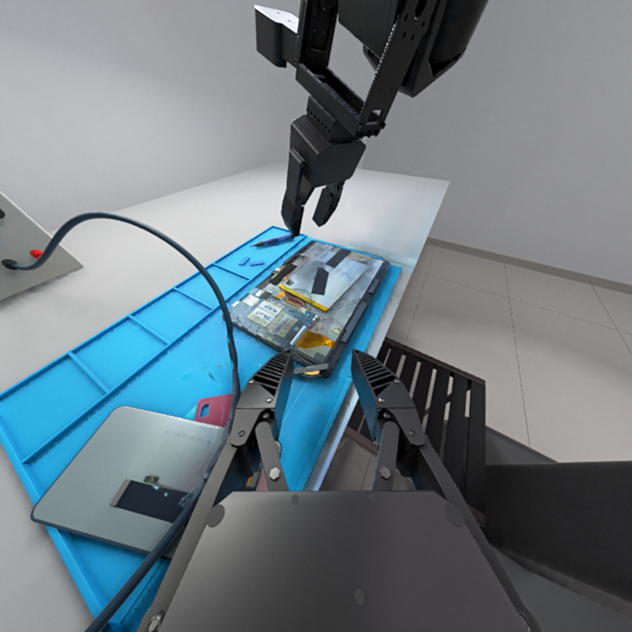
Input: Operator check: the opened tablet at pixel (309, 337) left or right of TCP?
Output: left
Input: how far is the opened tablet in front of gripper along the direction its pointing
Round it.
Output: 5 cm
Input: In gripper terms, how much left/right and up/down until the tool tip points at the spot at pixel (332, 147)? Round it.
Output: right 1 cm, then up 19 cm
Input: What's the remaining forward stroke to the spot at pixel (332, 147)? Round it.
Output: 12 cm
Input: Work out how much the end effector should move sideways and vertically to point at the spot at pixel (194, 299). Round it.
Output: left 18 cm, then up 2 cm
Input: What's the planar correction from the current tool axis to the spot at pixel (256, 316)? Round it.
Output: left 8 cm, then up 1 cm
